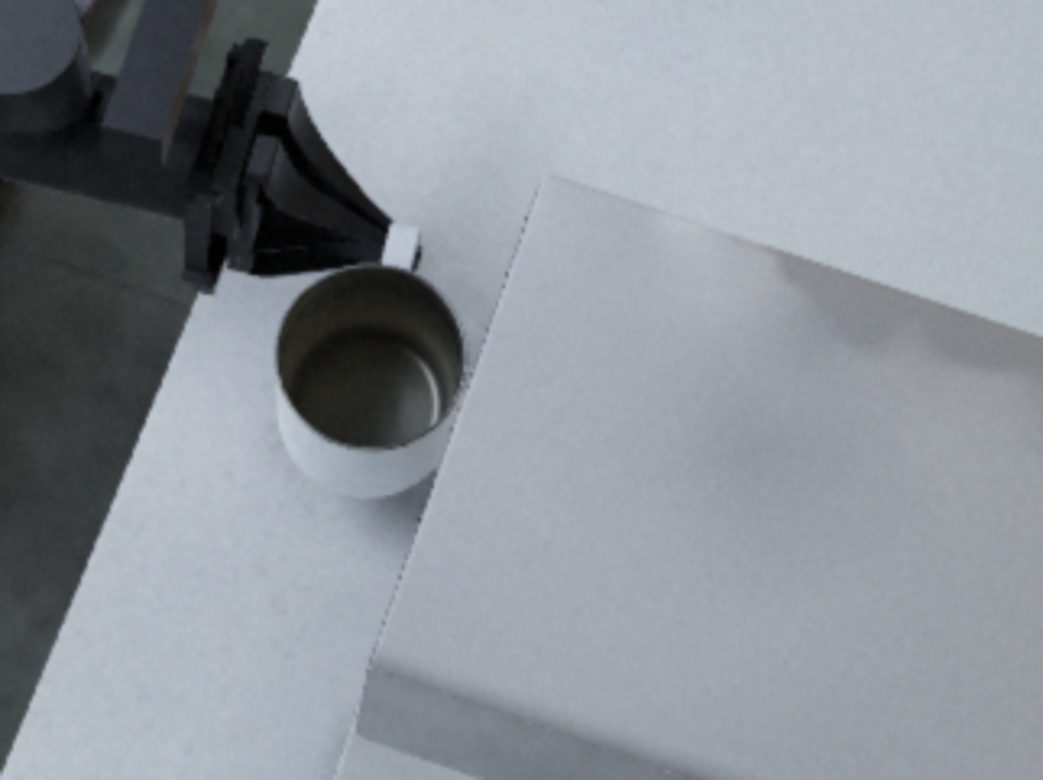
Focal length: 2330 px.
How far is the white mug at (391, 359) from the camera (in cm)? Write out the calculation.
Real size ~ 8.6 cm
Endpoints: (279, 408), (462, 329)
Size in pixels = sqrt((462 - 279)**2 + (408 - 329)**2) = 199 px
Distance = focal length * real size / size in pixels = 2330 * 8.6 / 199 = 100.7 cm
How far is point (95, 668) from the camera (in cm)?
107.6
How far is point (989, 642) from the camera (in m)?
0.726
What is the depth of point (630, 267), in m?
0.770
